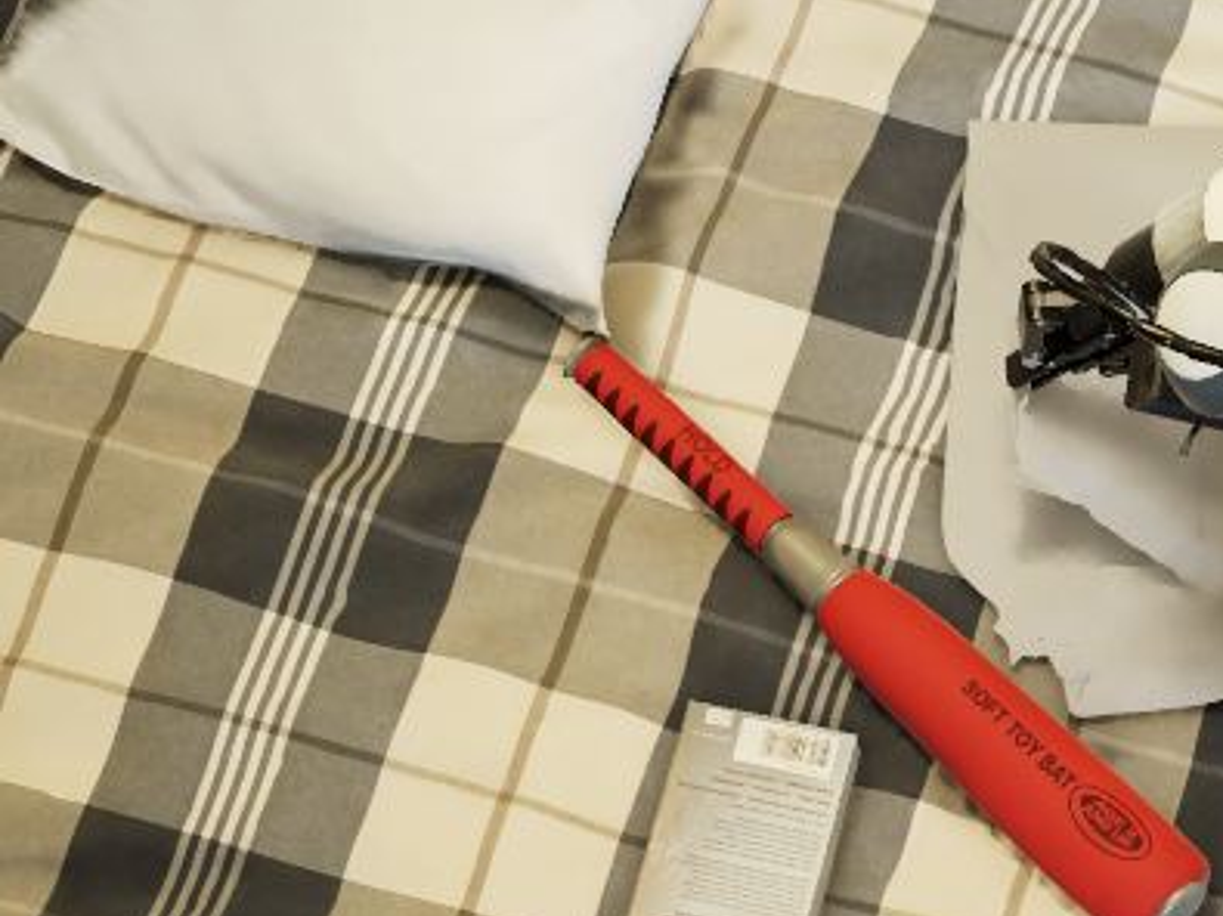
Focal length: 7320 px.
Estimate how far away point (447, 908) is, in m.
4.408
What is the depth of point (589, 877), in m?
4.434
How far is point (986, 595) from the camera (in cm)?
452.3
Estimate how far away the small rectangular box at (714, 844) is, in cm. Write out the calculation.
Actual size ≈ 11.1 cm
Opposite edges: (652, 829), (829, 873)
Size in the image = √((829 − 652)² + (873 − 829)²) = 182 px
Distance from the camera = focal length × actual size ÷ size in the image = 7320 × 11.1 ÷ 182 = 446.4 cm
